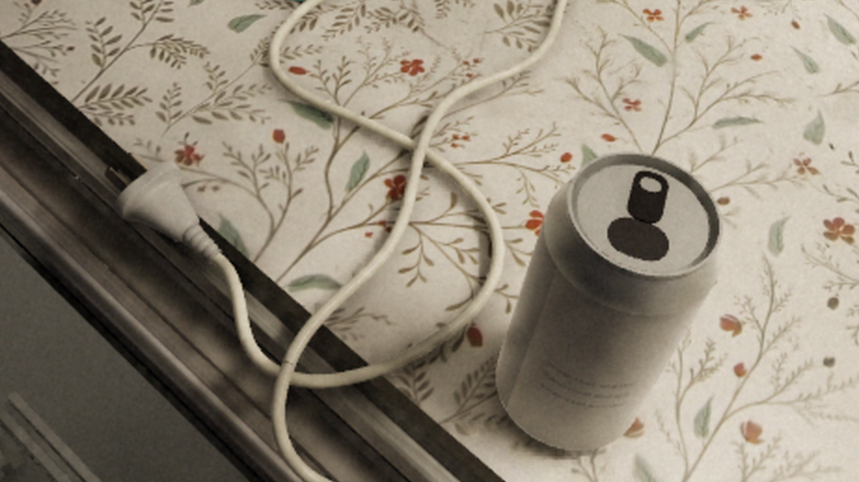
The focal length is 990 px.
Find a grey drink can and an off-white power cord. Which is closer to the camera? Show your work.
Grey drink can: pixel (606, 306), depth ≈ 33.8 cm
Off-white power cord: pixel (161, 192), depth ≈ 46.1 cm
Compare the depths: 33.8 < 46.1
Closer to the camera: grey drink can
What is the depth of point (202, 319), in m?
0.490
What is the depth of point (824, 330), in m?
0.493
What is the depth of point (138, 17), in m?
0.553
